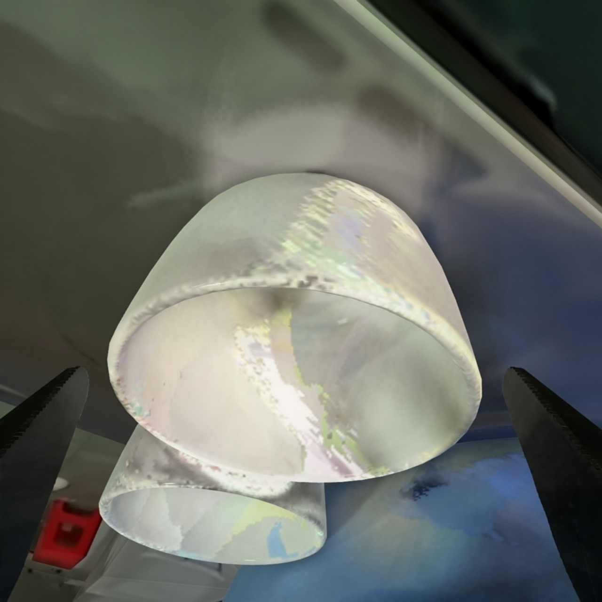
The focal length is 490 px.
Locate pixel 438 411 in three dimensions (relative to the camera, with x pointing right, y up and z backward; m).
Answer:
(0.029, -0.023, -0.104)

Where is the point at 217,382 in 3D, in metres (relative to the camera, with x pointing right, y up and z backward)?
(-0.021, -0.021, -0.126)

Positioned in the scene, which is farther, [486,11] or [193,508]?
[193,508]

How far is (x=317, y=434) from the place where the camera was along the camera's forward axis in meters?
0.126

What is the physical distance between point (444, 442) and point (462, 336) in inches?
1.25

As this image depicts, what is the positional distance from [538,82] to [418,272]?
0.088 m

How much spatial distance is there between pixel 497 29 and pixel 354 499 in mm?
154

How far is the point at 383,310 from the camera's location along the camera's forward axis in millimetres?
129

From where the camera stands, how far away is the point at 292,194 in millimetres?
88

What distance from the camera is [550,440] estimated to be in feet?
0.274

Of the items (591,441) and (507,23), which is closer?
(591,441)

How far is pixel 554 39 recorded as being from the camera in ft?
0.413

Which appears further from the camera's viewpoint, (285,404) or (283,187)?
(285,404)

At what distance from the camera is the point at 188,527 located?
0.181 metres

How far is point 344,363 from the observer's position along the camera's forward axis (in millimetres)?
134

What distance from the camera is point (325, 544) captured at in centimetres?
16.9

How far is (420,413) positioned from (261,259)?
0.059 metres

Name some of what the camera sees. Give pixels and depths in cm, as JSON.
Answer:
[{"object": "cup", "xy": [226, 332], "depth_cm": 13.2}]
